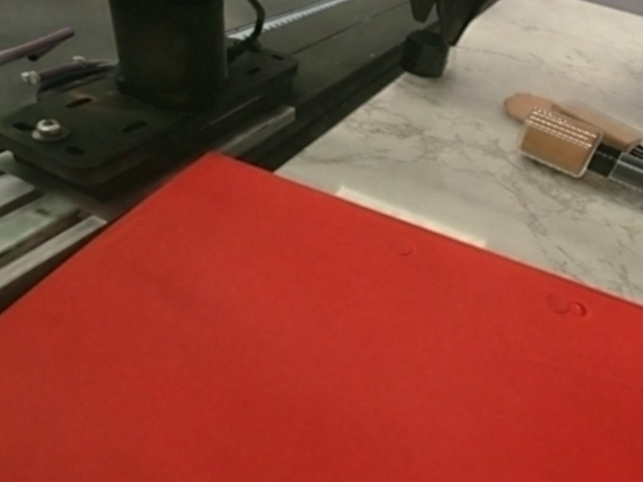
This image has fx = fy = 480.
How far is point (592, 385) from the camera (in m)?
0.190
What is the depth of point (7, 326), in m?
0.172
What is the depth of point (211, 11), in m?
0.271
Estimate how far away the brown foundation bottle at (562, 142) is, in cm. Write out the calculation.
Real size: about 7.0 cm
Opposite edges: (522, 125), (615, 165)
Size in pixels = sqrt((615 - 522)^2 + (165 - 125)^2) = 101 px
Depth = focal length * real size / size in pixels = 480 * 7.0 / 101 = 33.3 cm
